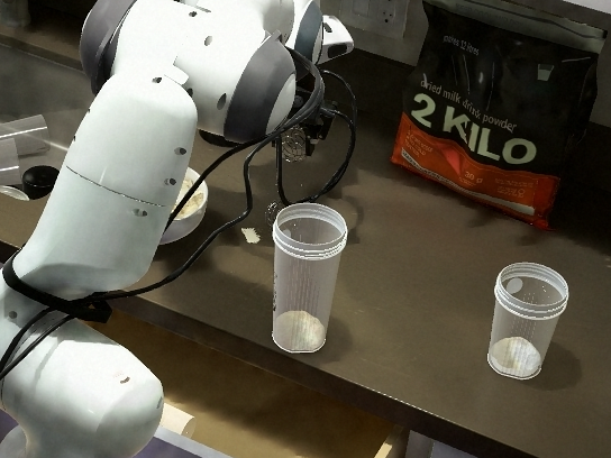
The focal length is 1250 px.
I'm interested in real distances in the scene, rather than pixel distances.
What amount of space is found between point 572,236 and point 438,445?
464mm

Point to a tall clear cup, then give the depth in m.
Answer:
[307, 277], 1.544 m

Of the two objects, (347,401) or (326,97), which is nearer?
(347,401)

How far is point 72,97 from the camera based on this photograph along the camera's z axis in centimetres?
223.8

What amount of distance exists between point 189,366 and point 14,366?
73.9cm

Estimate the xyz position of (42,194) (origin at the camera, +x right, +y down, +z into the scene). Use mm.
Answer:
(-454, -59, 2163)

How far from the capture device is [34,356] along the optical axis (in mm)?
1148

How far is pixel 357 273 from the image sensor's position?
1775mm

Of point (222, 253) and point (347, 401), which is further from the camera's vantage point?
point (222, 253)

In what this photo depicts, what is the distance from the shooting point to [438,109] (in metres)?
1.890

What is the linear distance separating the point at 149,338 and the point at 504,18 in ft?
2.314

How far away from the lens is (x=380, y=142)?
6.771 feet

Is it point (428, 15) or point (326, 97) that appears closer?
point (428, 15)

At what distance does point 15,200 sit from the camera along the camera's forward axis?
1843mm

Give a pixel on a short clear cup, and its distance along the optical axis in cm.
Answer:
[517, 354], 159.8 cm

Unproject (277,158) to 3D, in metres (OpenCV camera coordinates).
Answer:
(-0.036, -0.091, 1.622)

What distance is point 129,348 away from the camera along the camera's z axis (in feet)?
6.102

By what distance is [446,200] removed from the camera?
1.943 metres

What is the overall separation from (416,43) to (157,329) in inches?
24.76
